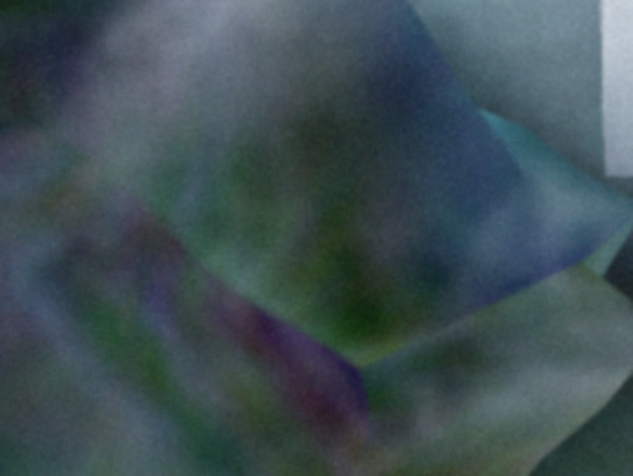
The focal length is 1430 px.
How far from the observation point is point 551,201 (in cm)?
6.9

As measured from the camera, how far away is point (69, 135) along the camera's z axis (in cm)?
6.3

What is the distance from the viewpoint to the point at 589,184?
7.1 cm

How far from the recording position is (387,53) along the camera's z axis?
0.07 metres

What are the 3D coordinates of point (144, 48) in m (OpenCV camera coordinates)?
(-0.007, -0.008, 0.062)

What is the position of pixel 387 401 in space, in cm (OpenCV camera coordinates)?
(0.3, 0.8, 6.9)

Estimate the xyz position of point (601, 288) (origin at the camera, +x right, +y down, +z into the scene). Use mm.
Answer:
(14, 2, 70)

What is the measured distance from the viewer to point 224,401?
2.64 inches

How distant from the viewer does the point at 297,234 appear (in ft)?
0.22

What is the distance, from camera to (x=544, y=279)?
0.07 m

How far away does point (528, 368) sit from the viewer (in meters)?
0.07

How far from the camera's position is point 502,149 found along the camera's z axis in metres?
0.07

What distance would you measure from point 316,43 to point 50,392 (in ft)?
0.07
